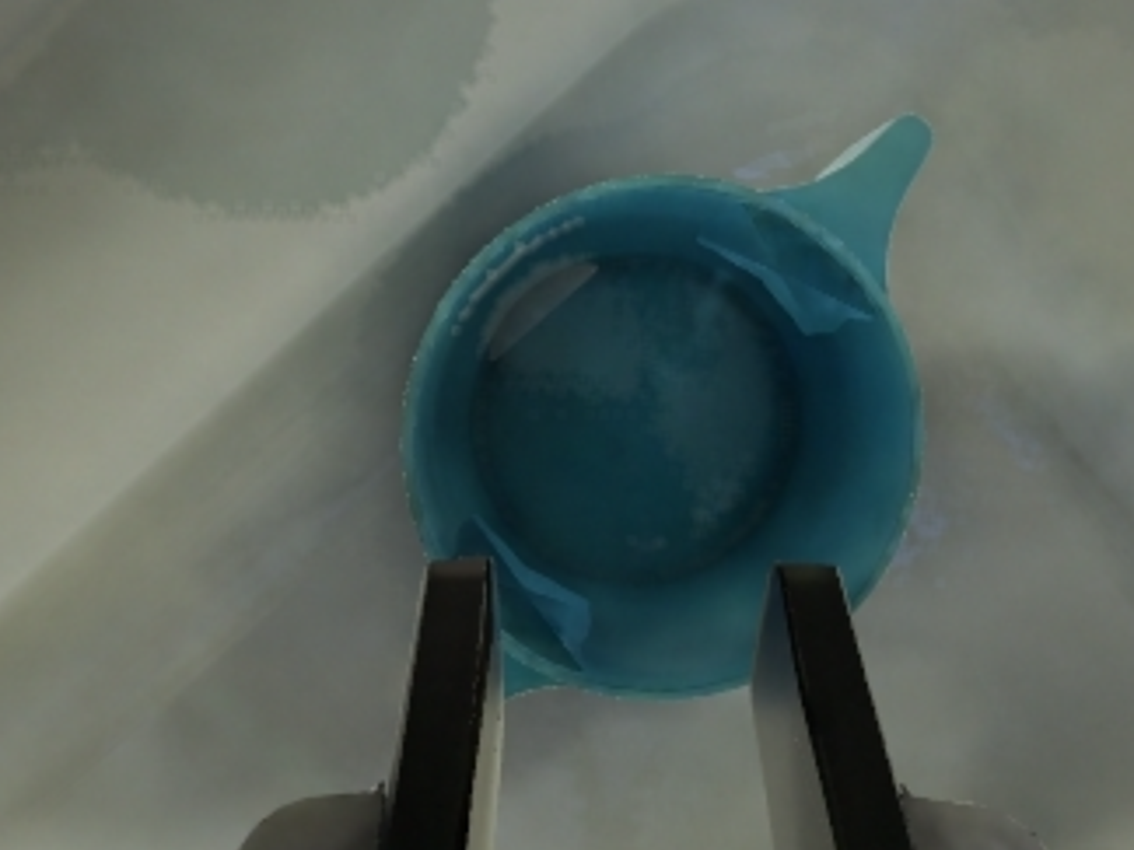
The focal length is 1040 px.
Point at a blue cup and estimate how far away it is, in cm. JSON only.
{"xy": [715, 411], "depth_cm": 25.4}
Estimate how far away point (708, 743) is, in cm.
27.3
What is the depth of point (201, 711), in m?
0.266
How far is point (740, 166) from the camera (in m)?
0.243
